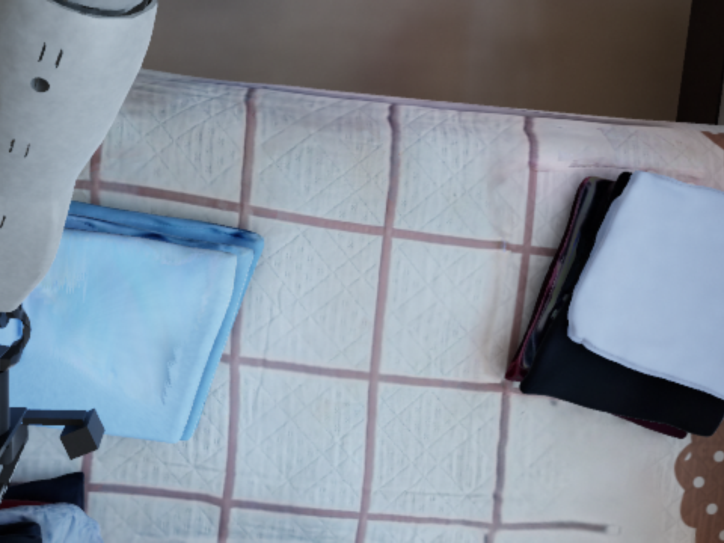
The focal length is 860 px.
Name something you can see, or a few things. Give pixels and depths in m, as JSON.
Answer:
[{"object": "dark shirt", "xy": [582, 242], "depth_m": 0.983}]

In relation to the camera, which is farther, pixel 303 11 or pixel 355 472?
pixel 303 11

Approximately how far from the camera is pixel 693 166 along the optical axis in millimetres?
1033

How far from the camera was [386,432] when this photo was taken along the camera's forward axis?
40.46 inches

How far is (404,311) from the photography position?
999 millimetres

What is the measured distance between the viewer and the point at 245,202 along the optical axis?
956 mm

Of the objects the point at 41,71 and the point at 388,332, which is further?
the point at 388,332

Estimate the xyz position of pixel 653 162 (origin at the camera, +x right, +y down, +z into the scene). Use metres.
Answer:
(0.348, -0.130, 1.028)

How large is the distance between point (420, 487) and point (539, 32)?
854 millimetres

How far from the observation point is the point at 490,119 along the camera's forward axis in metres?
1.019

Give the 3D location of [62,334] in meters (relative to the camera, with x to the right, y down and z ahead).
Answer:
(-0.303, 0.063, 0.859)

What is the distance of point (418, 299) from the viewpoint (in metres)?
0.999

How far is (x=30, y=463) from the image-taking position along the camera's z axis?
0.970m

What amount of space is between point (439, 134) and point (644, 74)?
0.712 m

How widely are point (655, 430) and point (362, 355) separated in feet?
1.215

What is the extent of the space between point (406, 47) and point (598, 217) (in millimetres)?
615

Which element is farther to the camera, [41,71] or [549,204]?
[549,204]

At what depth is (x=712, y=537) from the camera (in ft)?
3.625
